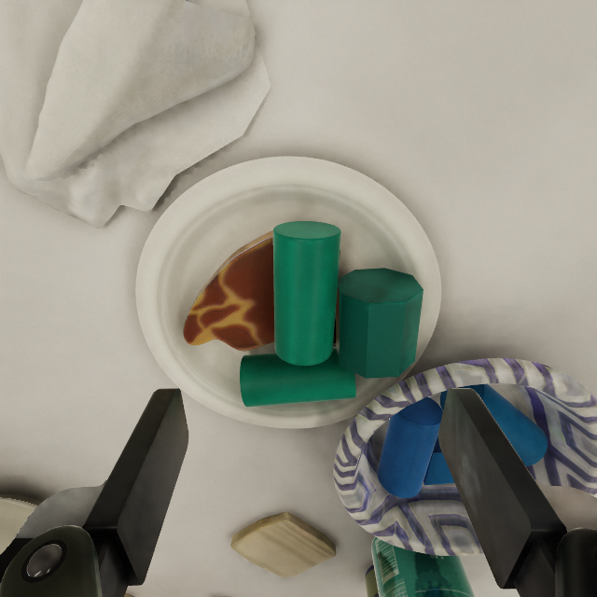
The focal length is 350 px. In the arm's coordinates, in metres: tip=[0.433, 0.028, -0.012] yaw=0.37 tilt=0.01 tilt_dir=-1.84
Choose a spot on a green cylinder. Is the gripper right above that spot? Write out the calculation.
Green cylinder: pixel (308, 282)
Going straight down, the gripper lands at: (309, 319)
Offset right in the picture ≈ -0.001 m
Offset up in the picture ≈ 0.017 m
Picture right, in the arm's axes = (cos(yaw), sin(yaw)) = (cos(0.37), sin(0.37)) = (0.932, 0.362)
Picture up, in the arm's axes = (-sin(yaw), cos(yaw)) = (-0.362, 0.932)
Move = offset right × picture right + offset up × picture up = -0.001 × (0.932, 0.362) + 0.017 × (-0.362, 0.932) = (-0.007, 0.015) m
Target = tip + move = (0.433, 0.028) + (-0.007, 0.015) = (0.426, 0.043) m
Length of the move = √((-0.007)² + 0.015²) = 0.017 m
Lined up (within 0.02 m)? 0.017 < 0.02, so yes
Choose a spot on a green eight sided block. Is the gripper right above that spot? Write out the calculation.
Green eight sided block: pixel (369, 347)
Going straight down, the gripper lands at: (309, 319)
Offset right in the picture ≈ 0.027 m
Offset up in the picture ≈ -0.015 m
Picture right, in the arm's axes = (cos(yaw), sin(yaw)) = (cos(0.37), sin(0.37)) = (0.932, 0.362)
Picture up, in the arm's axes = (-sin(yaw), cos(yaw)) = (-0.362, 0.932)
Move = offset right × picture right + offset up × picture up = 0.027 × (0.932, 0.362) + (-0.015) × (-0.362, 0.932) = (0.031, -0.004) m
Target = tip + move = (0.433, 0.028) + (0.031, -0.004) = (0.464, 0.024) m
Length of the move = √(0.031² + (-0.004)²) = 0.031 m
Lined up (within 0.02 m)? 0.031 ≥ 0.02, so no
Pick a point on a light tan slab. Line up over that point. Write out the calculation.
Light tan slab: pixel (291, 536)
Going straight down, the gripper lands at: (309, 319)
Offset right in the picture ≈ -0.010 m
Offset up in the picture ≈ -0.219 m
Picture right, in the arm's axes = (cos(yaw), sin(yaw)) = (cos(0.37), sin(0.37)) = (0.932, 0.362)
Picture up, in the arm's axes = (-sin(yaw), cos(yaw)) = (-0.362, 0.932)
Move = offset right × picture right + offset up × picture up = -0.010 × (0.932, 0.362) + (-0.219) × (-0.362, 0.932) = (0.070, -0.208) m
Target = tip + move = (0.433, 0.028) + (0.070, -0.208) = (0.503, -0.180) m
Length of the move = √(0.070² + (-0.208)²) = 0.219 m
Lined up before the move (within 0.02 m)? 0.219 ≥ 0.02, so no
